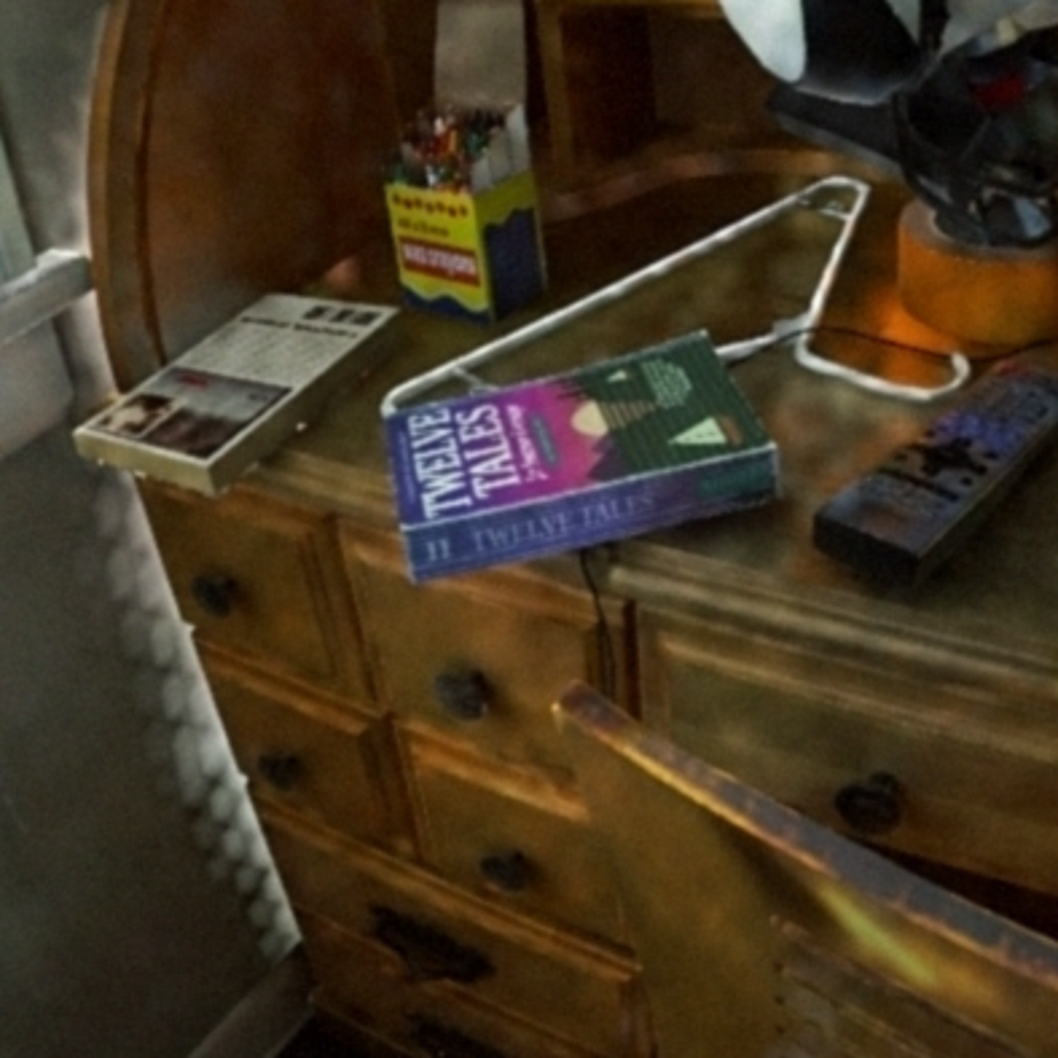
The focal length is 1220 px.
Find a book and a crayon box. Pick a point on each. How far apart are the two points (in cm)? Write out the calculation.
Book: pixel (702, 460), depth: about 51.5 cm
Crayon box: pixel (498, 221), depth: about 71.8 cm
Difference across the image: about 14.5 cm
Depth difference = 71.8 - 51.5 = 20.3 cm
Distance = sqrt(difference across the image^2 + depth difference^2) = sqrt(14.5^2 + 20.3^2) = 24.9 cm
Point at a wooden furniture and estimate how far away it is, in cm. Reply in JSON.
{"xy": [930, 994], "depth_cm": 29.5}
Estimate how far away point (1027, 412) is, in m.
0.529
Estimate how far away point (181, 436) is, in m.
0.635
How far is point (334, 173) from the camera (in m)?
0.841
